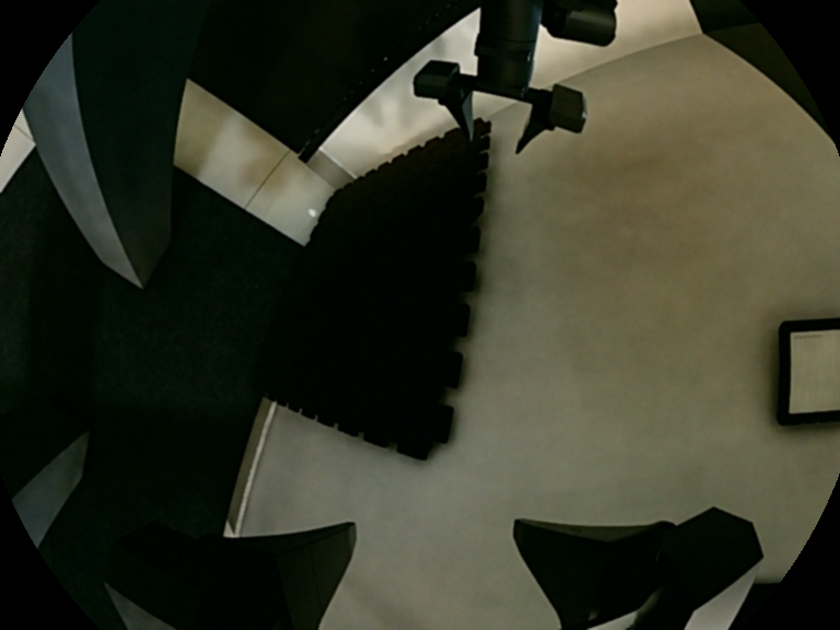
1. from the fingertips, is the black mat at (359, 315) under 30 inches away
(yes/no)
yes
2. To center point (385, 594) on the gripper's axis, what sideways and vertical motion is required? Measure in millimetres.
left by 44, down by 172
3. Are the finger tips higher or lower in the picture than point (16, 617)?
higher
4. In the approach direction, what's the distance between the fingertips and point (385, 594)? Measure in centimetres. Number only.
13
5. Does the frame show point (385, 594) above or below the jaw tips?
below
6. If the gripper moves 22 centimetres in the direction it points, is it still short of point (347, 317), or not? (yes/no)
yes
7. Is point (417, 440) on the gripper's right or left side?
left
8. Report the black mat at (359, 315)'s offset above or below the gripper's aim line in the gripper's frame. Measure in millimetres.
up by 153
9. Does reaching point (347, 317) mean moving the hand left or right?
left
